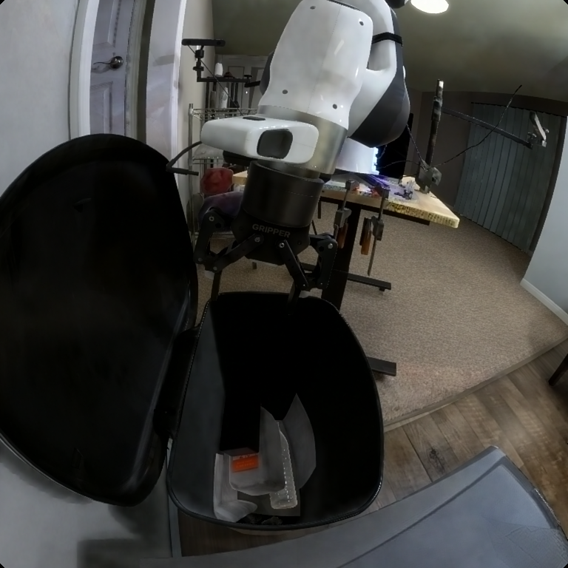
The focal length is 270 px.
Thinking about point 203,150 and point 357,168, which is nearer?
point 357,168

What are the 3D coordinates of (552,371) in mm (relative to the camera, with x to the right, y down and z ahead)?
(1679, 547, 1060)

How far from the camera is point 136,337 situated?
0.31m

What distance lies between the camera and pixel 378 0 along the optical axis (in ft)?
0.73

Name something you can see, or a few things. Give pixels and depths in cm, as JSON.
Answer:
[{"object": "clamp", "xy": [352, 184], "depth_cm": 63.1}, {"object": "black rectangular box", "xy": [238, 426], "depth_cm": 52.4}]

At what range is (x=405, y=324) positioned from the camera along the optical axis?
1430 millimetres

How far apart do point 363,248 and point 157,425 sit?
68.0 cm

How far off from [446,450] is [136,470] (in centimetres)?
104.1

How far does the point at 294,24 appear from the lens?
0.16 metres

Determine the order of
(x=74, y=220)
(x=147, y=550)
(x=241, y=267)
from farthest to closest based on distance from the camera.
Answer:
1. (x=241, y=267)
2. (x=147, y=550)
3. (x=74, y=220)

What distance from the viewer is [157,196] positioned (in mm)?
373

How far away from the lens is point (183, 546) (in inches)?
18.70

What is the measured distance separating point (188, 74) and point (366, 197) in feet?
4.40

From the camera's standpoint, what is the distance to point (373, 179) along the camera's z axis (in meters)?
0.77

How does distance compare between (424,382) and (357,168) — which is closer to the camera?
(357,168)

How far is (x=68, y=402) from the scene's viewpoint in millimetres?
164

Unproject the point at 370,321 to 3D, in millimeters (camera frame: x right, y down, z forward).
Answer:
(474, 204, 1437)

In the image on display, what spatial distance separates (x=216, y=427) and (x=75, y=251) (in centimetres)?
43.5
